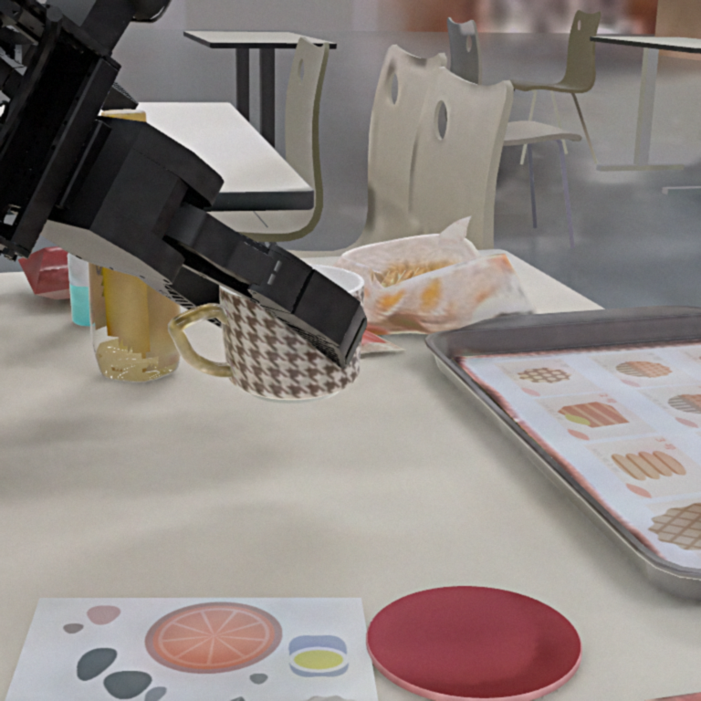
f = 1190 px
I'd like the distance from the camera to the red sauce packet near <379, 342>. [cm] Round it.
90 cm
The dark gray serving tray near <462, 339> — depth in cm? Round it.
88 cm
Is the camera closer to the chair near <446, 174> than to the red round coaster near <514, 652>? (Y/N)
N
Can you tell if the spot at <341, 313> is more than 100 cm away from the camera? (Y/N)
N
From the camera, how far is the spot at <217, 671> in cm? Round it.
48 cm
